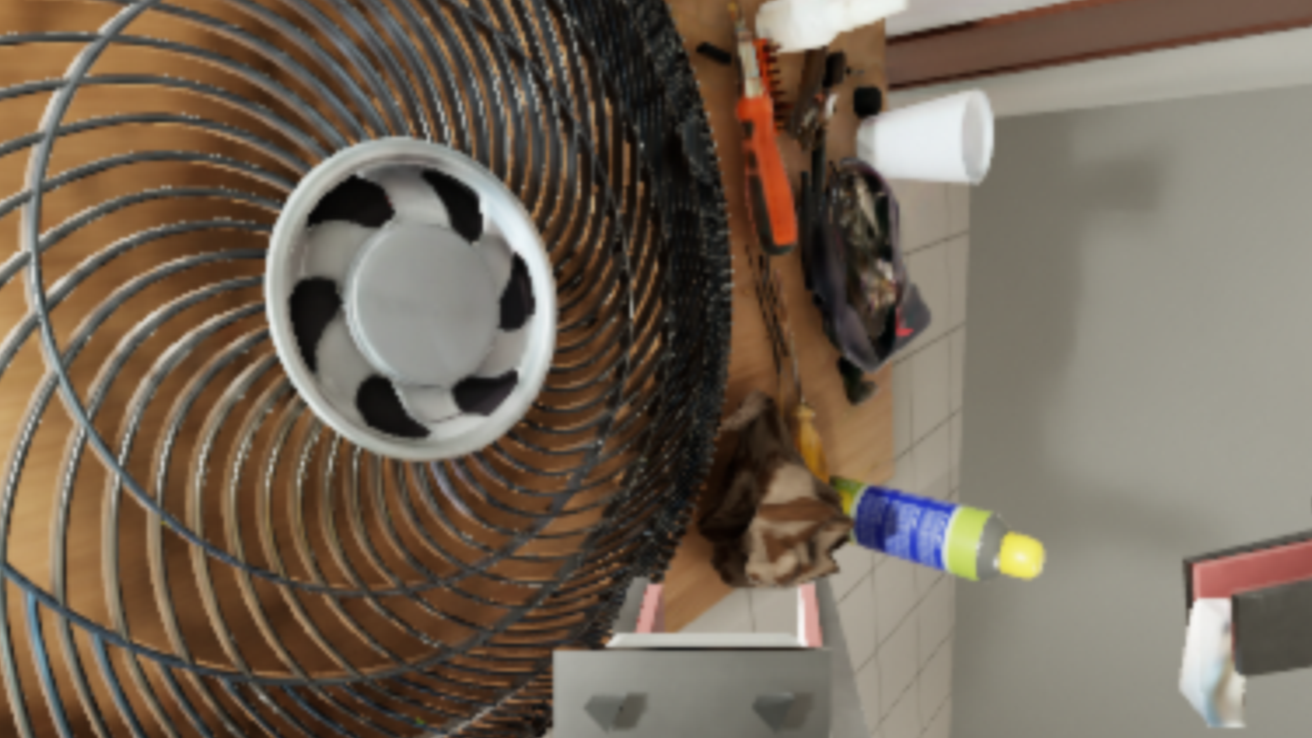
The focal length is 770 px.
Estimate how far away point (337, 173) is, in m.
0.266
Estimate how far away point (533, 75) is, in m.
0.338
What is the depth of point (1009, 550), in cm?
69.8
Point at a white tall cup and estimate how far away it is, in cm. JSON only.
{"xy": [932, 148], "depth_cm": 70.7}
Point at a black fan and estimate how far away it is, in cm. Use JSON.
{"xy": [432, 351], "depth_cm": 30.9}
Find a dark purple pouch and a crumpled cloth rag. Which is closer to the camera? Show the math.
Dark purple pouch: at (823, 271), depth: about 69.9 cm
Crumpled cloth rag: at (774, 505), depth: about 59.6 cm
Comparison: 59.6 < 69.9
Closer: crumpled cloth rag
